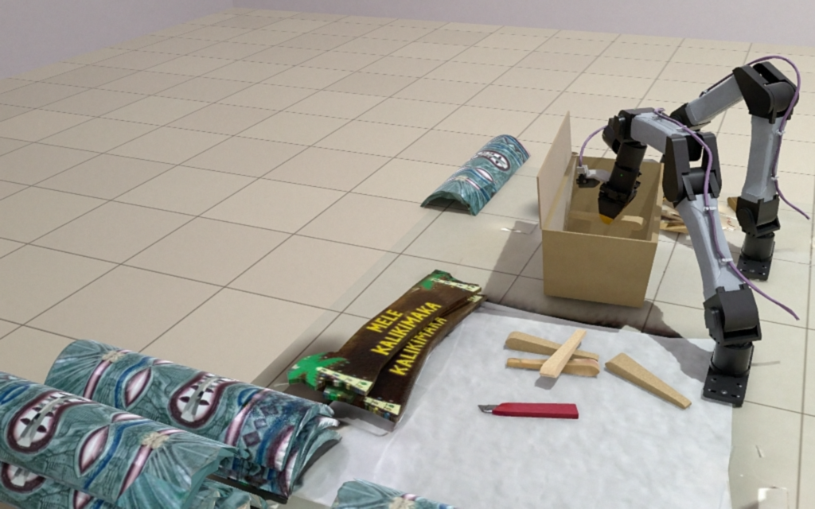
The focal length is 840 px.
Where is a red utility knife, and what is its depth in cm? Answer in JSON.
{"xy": [501, 409], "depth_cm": 147.1}
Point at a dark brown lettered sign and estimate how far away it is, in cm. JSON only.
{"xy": [418, 305], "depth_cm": 173.1}
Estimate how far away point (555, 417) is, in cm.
146.0
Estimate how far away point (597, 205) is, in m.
2.068
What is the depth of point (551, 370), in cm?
152.8
